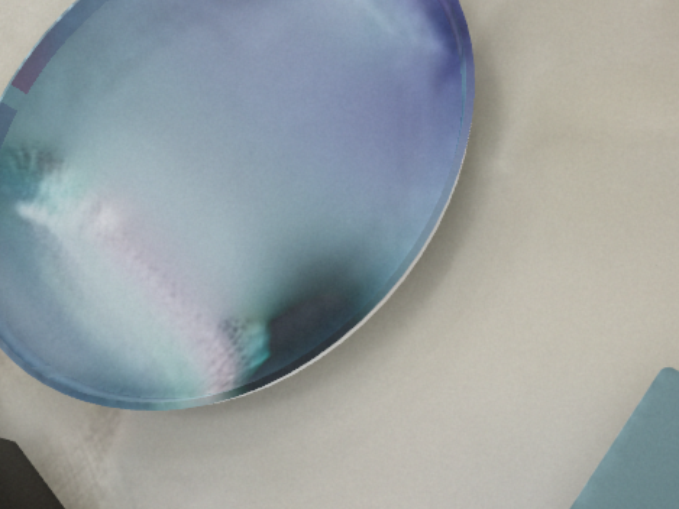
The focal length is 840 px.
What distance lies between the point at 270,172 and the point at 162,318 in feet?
0.259

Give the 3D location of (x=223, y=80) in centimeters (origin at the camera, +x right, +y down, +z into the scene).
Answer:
(-5.6, -8.4, 40.3)

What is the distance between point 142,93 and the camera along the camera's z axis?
0.422 meters

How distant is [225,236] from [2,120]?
5.90 inches

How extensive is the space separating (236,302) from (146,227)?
0.067 metres

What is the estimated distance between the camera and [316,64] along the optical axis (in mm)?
381

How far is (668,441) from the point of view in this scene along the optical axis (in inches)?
8.99

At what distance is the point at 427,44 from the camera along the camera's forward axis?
1.150ft

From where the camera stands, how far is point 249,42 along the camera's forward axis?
405 millimetres

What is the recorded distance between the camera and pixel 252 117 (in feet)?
1.262

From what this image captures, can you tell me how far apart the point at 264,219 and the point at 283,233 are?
0.042 ft

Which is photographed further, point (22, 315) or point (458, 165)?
point (22, 315)

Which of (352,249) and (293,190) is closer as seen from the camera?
(352,249)

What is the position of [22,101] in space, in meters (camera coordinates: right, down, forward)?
(-0.165, -0.080, 0.430)

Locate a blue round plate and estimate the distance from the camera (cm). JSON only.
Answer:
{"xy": [154, 152], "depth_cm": 40.1}

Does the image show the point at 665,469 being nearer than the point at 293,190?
Yes

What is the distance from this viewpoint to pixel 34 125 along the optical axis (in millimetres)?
429

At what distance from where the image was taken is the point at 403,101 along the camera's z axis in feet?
1.157
